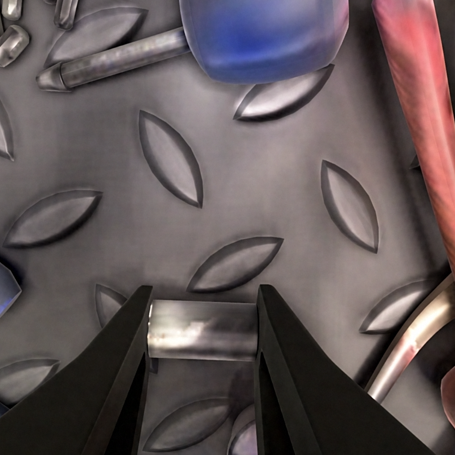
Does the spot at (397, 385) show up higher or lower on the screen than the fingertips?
lower
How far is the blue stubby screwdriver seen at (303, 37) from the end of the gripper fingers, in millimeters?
62 millimetres
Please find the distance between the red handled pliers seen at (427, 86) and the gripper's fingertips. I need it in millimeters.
67 millimetres
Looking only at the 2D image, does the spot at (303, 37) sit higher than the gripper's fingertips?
yes
